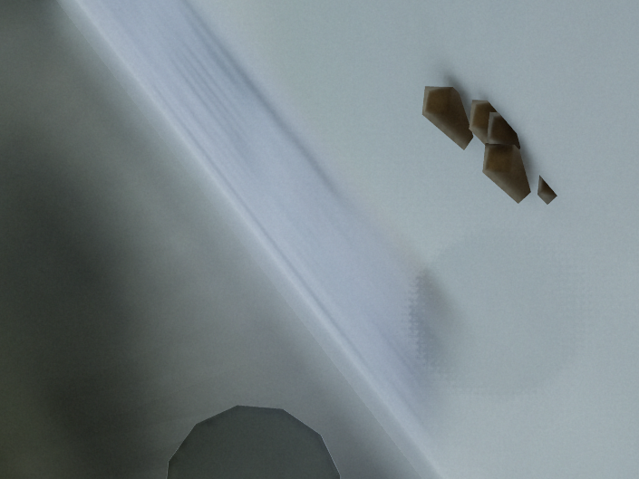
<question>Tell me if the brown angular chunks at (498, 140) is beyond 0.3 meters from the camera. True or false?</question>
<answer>False</answer>
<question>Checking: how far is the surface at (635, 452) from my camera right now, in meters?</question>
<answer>Approx. 0.25 meters</answer>
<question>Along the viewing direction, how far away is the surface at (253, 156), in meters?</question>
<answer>Approx. 0.34 meters</answer>
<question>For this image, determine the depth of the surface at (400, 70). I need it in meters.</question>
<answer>Approx. 0.24 meters</answer>
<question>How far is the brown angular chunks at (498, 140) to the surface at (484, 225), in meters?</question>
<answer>Approx. 0.03 meters</answer>
